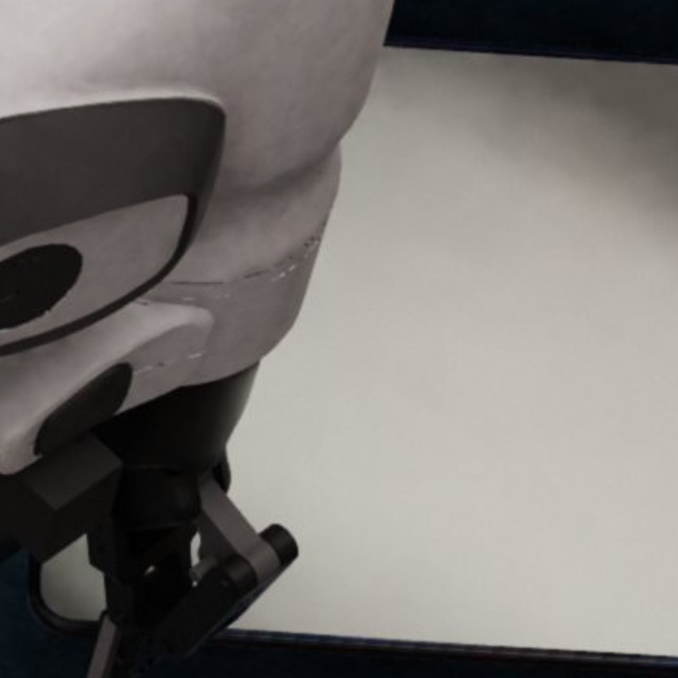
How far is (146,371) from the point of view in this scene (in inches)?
47.52

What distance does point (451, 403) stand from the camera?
1.432 meters

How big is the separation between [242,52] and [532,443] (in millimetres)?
335

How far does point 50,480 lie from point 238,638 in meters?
0.194

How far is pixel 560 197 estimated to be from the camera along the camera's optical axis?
1475 mm

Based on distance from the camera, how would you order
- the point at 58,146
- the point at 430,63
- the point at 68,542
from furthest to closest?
the point at 430,63, the point at 68,542, the point at 58,146

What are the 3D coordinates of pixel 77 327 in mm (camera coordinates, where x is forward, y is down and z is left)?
(1139, -3, 65)

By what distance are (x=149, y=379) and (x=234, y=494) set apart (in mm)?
204

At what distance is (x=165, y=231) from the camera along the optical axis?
113.1 centimetres

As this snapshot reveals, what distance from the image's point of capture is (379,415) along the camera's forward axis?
142.8 cm

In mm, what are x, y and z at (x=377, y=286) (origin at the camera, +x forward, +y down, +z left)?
(1453, -17, -12)

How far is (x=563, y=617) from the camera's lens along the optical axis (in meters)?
1.395

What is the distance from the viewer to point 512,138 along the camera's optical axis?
1.485 meters

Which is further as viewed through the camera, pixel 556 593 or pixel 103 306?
pixel 556 593

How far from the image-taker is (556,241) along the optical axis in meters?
1.466

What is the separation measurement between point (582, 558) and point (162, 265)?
0.985 ft

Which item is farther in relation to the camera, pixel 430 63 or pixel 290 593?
pixel 430 63

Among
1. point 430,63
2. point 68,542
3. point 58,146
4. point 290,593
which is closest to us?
point 58,146

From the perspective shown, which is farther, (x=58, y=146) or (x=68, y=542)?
(x=68, y=542)

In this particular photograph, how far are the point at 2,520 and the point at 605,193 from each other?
0.325m

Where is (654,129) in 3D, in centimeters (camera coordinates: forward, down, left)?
(149.1, -6.8, -10.2)

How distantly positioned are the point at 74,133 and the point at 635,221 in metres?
0.406

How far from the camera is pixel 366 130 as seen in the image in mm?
1484
